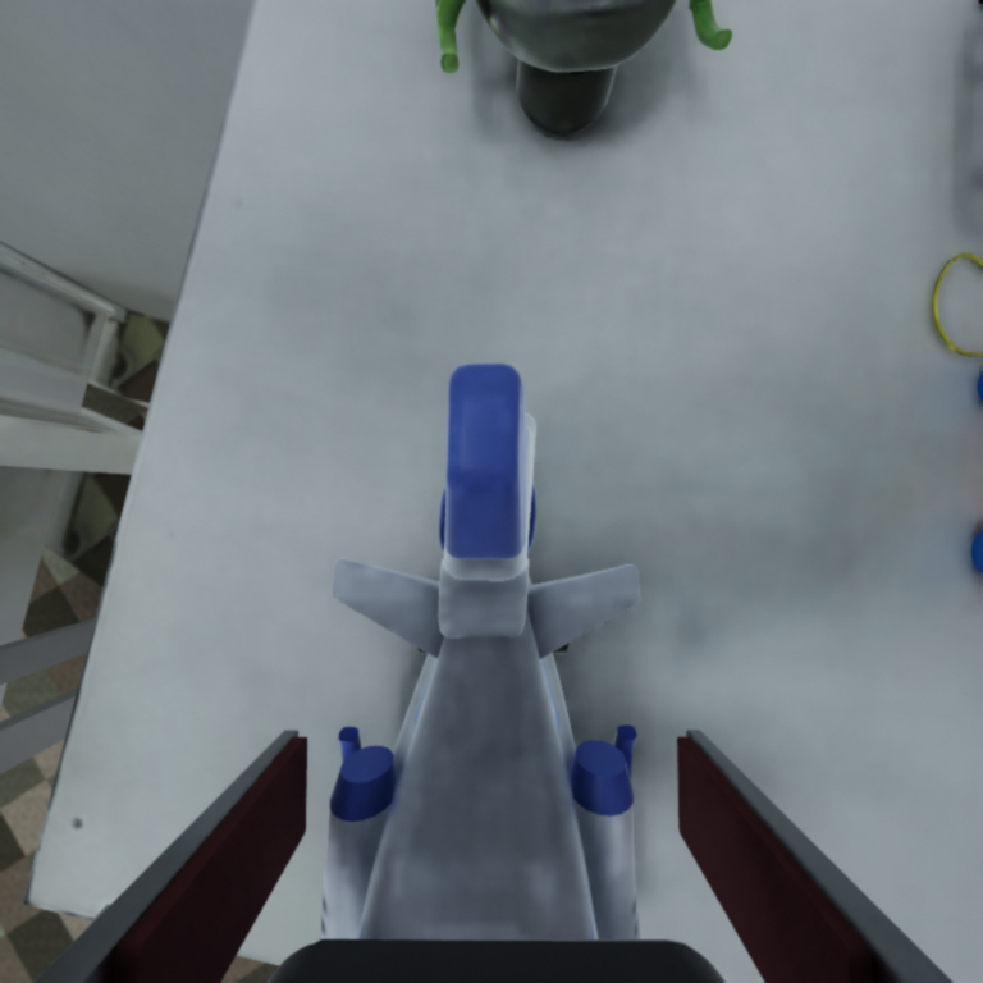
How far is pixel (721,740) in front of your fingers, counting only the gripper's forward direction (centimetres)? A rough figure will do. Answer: ~5 cm
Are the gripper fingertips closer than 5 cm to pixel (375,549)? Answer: No
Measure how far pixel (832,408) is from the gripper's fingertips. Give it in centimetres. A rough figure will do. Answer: ~18 cm
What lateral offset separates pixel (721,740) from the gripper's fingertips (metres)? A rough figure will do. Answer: 0.09 m right
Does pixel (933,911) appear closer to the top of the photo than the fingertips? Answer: No
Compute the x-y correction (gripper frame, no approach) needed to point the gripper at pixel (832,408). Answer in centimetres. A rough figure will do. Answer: 14 cm right, 11 cm up
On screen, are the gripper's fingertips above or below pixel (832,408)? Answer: Below
